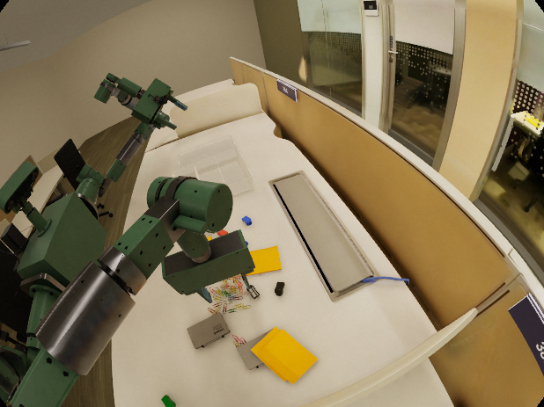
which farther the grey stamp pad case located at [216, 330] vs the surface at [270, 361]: the grey stamp pad case located at [216, 330]
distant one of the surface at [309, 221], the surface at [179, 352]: the surface at [309, 221]
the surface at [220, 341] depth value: 45 cm
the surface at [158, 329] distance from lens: 49 cm
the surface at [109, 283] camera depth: 14 cm
